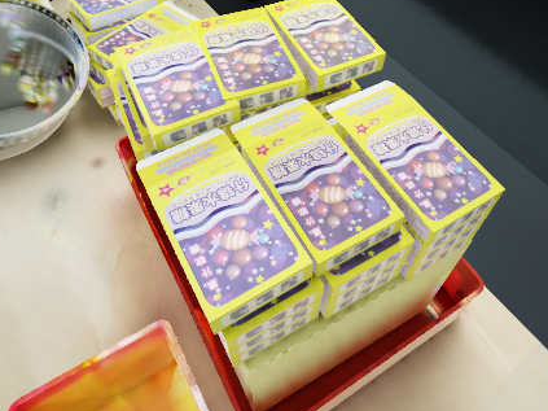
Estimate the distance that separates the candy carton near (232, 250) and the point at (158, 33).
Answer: 588 mm
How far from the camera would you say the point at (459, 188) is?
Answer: 469 mm
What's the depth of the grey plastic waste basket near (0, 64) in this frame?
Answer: 891 mm
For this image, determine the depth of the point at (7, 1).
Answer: 793 mm
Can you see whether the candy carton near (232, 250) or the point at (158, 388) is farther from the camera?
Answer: the point at (158, 388)
